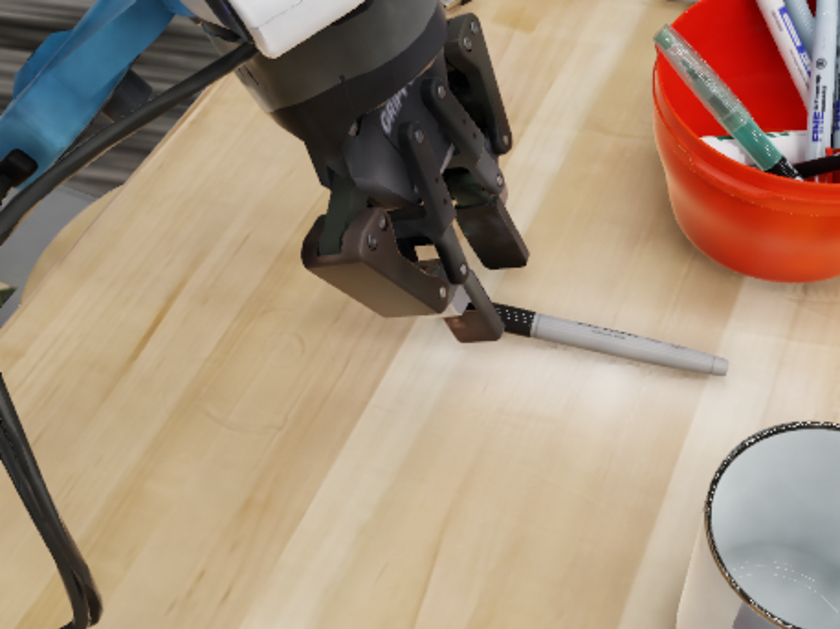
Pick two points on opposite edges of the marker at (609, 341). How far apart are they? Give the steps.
Actual size: about 8.6 cm
Edges: (532, 324), (728, 368)
Apparent size = sqrt((728 - 532)^2 + (368 - 324)^2) = 201 px
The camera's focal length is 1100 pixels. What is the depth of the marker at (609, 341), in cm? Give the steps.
Distance = focal length * actual size / apparent size = 1100 * 8.6 / 201 = 47.1 cm
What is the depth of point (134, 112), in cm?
32.4
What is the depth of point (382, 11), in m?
0.349
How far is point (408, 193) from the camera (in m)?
0.401
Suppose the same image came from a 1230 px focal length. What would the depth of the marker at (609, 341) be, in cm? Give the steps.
Distance = focal length * actual size / apparent size = 1230 * 8.6 / 201 = 52.6 cm
